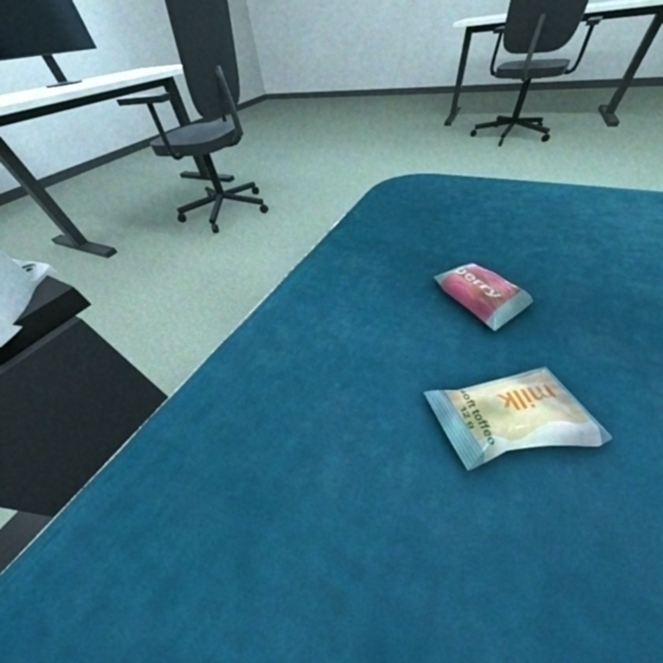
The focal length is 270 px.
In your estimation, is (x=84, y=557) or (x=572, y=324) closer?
(x=84, y=557)

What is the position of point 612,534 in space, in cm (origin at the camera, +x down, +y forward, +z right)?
(8.2, 11.1, 11.3)

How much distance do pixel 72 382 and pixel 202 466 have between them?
0.194 metres

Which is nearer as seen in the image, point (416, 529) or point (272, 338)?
point (416, 529)

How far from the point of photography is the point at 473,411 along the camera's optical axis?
13.6cm

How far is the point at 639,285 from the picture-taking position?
19.9 cm

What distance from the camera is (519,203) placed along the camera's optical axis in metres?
0.294

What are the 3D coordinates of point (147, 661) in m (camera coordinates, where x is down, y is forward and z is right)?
(0.120, 0.099, -0.067)

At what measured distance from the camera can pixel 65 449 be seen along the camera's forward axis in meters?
0.255

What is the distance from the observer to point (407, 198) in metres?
0.325

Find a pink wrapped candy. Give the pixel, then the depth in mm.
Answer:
[494, 309], 181 mm

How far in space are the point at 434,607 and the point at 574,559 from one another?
5.8cm

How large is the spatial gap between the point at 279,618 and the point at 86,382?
26.3cm

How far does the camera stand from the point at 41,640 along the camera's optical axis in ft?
0.346

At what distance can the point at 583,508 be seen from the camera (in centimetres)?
11.7

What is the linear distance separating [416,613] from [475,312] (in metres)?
0.162

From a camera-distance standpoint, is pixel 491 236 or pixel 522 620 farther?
pixel 491 236

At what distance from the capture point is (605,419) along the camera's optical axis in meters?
0.140
